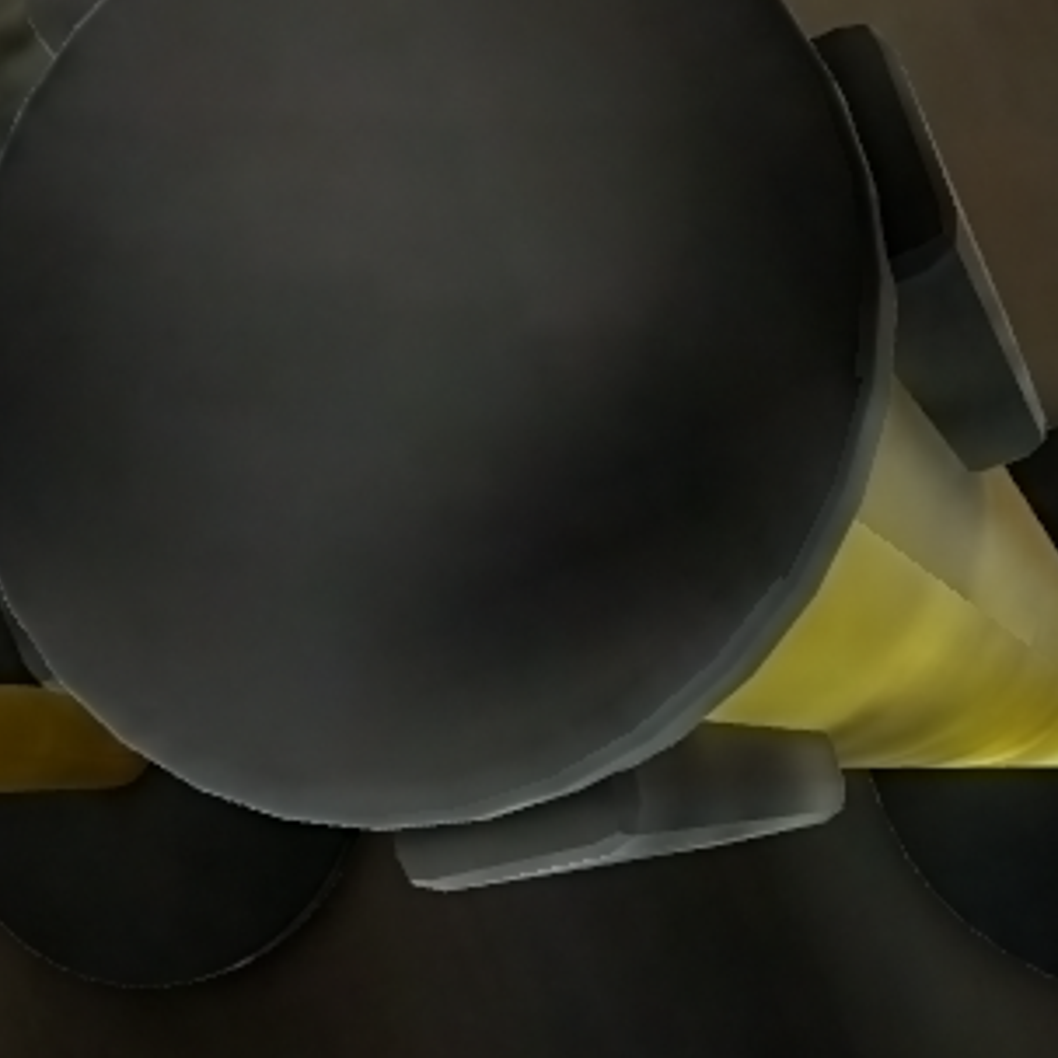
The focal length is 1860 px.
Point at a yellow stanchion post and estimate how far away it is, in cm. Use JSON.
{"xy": [431, 197], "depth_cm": 12.5}
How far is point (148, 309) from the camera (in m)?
0.132
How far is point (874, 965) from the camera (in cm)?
106.1
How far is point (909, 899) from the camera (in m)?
1.058
